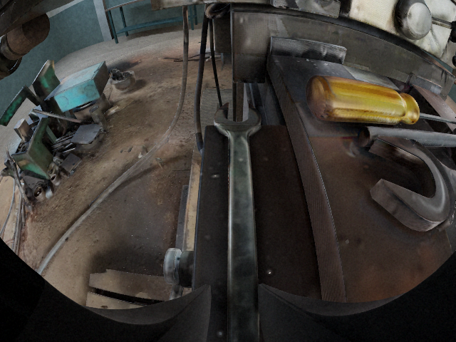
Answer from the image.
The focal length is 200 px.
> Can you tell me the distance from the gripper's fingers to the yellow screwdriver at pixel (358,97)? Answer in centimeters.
13.5 centimeters
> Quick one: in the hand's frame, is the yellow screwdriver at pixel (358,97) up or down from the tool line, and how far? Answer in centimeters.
up by 10.4 centimeters
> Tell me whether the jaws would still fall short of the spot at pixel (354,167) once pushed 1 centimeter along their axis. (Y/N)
Y
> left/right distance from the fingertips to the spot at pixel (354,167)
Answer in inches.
right by 2.7 inches
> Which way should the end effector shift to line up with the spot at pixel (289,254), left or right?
right
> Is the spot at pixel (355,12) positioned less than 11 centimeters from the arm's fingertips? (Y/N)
N
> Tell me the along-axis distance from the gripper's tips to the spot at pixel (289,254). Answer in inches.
0.8 inches
